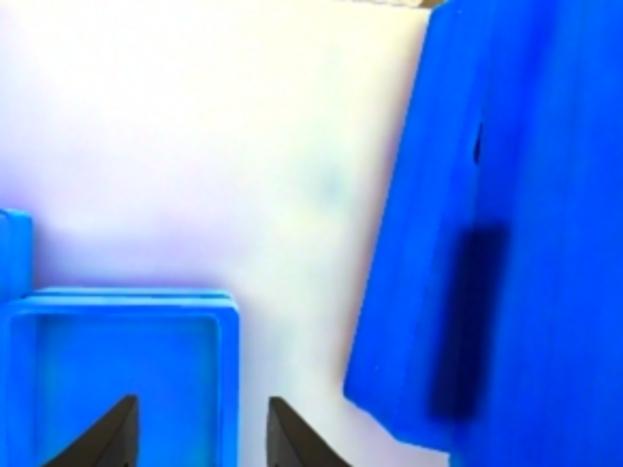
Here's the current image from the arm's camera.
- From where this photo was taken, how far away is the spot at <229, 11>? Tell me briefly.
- Roughly 7.7 inches.
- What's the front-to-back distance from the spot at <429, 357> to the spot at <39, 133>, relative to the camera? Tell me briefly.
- Around 0.9 inches deeper.
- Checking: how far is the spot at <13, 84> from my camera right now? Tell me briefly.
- I'd say 7.0 inches.
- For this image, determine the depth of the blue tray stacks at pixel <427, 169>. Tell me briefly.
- Its depth is about 6.9 inches.
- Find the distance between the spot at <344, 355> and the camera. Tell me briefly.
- Approximately 7.8 inches.
